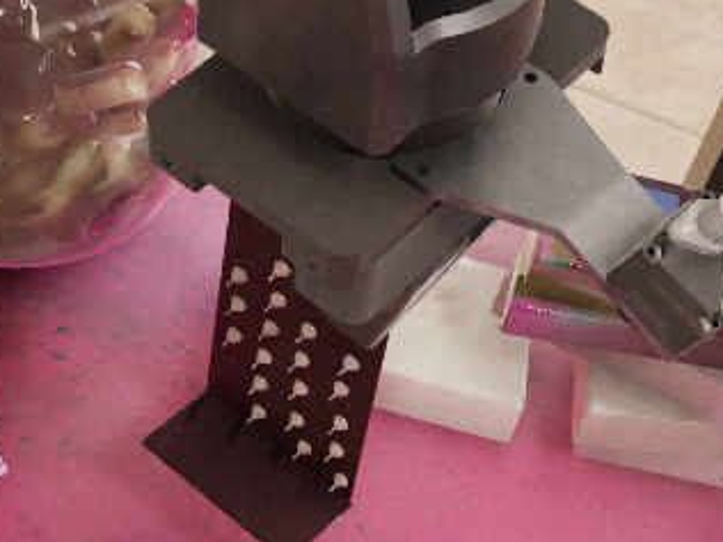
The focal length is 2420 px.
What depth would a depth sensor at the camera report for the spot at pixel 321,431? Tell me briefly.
27.6 in or so.
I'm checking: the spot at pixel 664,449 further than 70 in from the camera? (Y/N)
N.
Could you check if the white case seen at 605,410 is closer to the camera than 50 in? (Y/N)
Y.
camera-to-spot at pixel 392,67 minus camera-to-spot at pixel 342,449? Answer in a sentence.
I'd say -7.4 in.
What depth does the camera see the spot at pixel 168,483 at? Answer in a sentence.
The spot at pixel 168,483 sits about 29.9 in away.
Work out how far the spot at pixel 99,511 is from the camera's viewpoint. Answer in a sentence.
That's 29.4 in.
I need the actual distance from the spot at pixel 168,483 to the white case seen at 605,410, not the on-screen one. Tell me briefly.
5.5 in
